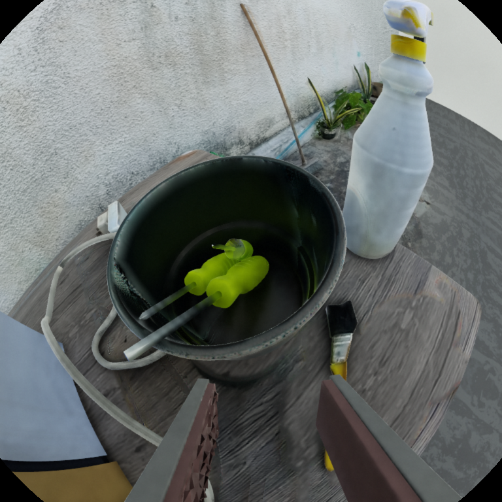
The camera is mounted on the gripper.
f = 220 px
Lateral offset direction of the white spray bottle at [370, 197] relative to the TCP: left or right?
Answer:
Right, as far as I can tell.
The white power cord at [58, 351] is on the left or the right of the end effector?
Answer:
I'd say left.
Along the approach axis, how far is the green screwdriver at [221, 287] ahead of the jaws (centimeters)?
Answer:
Approx. 9.9 centimeters.
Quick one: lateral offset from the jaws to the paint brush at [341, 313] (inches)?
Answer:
3.4 inches to the right to line up with the paint brush at [341, 313].
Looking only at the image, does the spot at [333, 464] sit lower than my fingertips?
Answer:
Yes.
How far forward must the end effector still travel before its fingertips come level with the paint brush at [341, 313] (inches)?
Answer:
About 6.0 inches.
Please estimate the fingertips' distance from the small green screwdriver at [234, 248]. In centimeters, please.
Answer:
Around 13.3 centimeters, I'd say.
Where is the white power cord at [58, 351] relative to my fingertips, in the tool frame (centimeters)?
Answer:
In the gripper's own frame, the offset from the fingertips to the white power cord at [58, 351] is 16.9 centimeters to the left, 3.1 centimeters down and 7.0 centimeters forward.
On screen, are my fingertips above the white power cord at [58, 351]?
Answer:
No.
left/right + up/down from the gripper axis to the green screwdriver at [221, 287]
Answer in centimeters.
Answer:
In the tool frame, pointing the fingers straight at the green screwdriver at [221, 287] calls for a shift of 2.7 centimeters to the left and 2.9 centimeters up.
